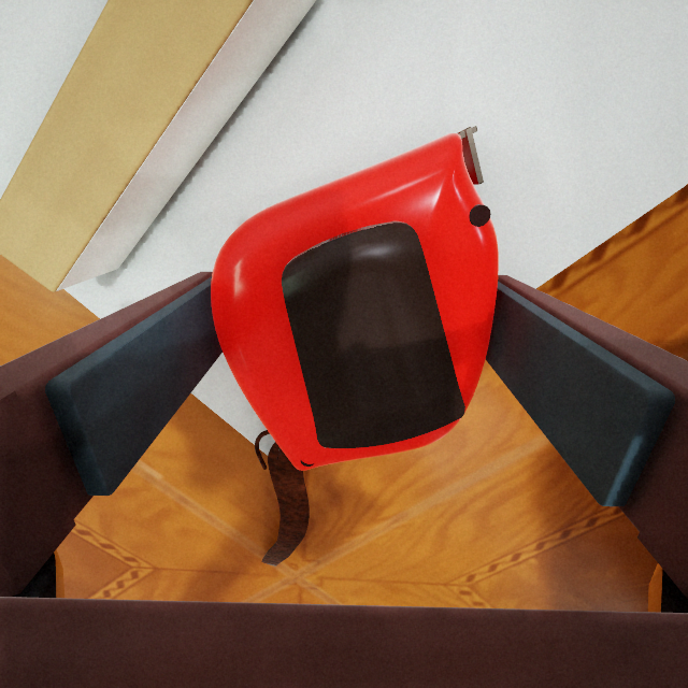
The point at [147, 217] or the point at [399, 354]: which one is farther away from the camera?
point at [147, 217]
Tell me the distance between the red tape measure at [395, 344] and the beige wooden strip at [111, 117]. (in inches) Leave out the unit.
3.2
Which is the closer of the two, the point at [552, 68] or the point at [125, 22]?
point at [125, 22]
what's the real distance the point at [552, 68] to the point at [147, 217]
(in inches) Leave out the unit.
5.0
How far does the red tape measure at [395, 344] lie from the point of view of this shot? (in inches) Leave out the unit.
3.1
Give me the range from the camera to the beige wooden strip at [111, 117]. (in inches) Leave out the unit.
3.1
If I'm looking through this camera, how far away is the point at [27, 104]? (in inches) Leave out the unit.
4.0
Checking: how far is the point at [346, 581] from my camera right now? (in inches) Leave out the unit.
9.1
